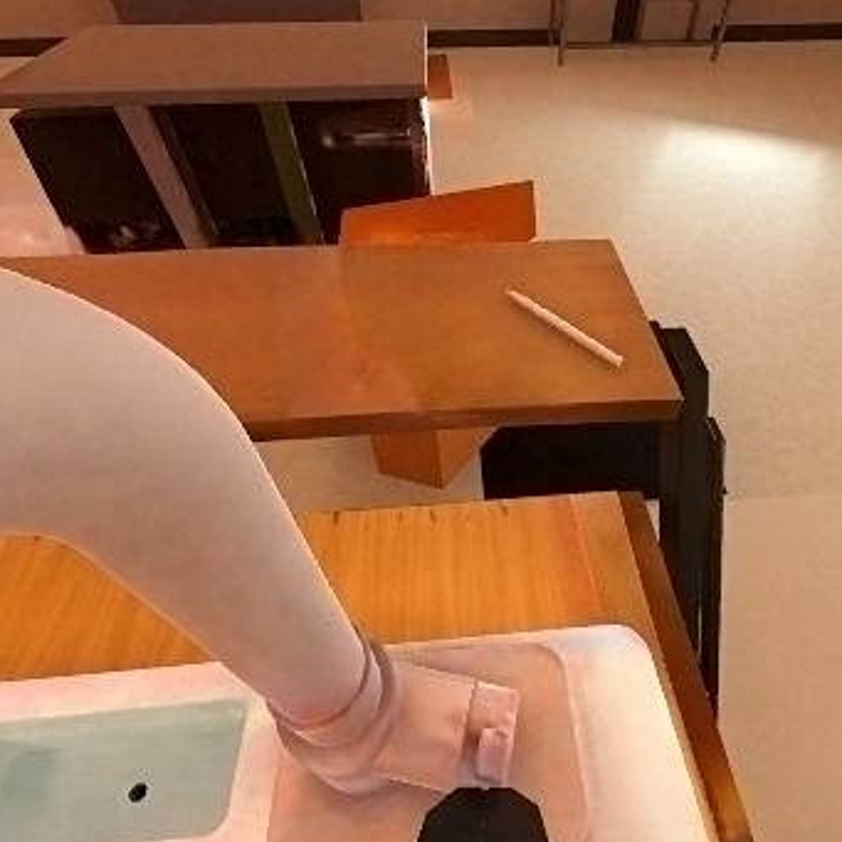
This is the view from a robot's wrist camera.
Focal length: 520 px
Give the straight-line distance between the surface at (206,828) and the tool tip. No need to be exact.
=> 5 in
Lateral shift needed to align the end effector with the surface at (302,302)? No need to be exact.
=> left by 4 in
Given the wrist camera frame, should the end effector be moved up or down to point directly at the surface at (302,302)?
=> up
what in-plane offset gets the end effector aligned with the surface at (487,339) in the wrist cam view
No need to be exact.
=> right by 0 in and up by 4 in
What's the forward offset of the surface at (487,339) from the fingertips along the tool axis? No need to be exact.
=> 8 in
